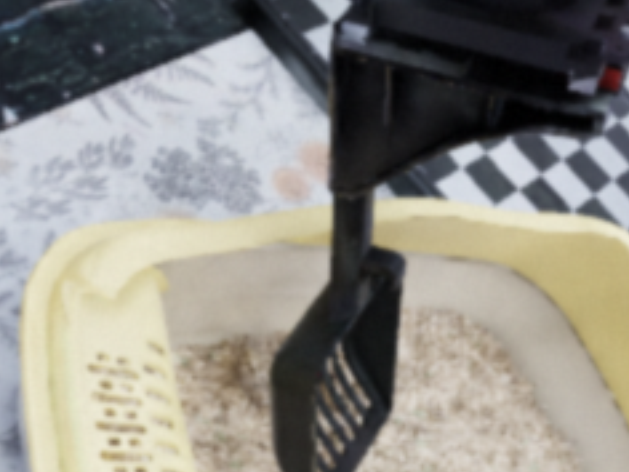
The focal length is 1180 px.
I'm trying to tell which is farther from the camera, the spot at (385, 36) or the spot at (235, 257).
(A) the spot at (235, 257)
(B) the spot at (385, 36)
A
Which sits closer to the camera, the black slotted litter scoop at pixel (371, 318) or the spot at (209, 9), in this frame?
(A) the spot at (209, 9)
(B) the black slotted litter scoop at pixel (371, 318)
B
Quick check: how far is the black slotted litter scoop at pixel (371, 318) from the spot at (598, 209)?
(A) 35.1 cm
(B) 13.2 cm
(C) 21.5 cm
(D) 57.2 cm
A
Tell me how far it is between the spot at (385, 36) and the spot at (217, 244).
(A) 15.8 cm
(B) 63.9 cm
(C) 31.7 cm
A
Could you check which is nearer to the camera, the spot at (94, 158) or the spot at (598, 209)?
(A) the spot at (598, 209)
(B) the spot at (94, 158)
B
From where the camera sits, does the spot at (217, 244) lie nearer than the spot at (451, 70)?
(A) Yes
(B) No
B
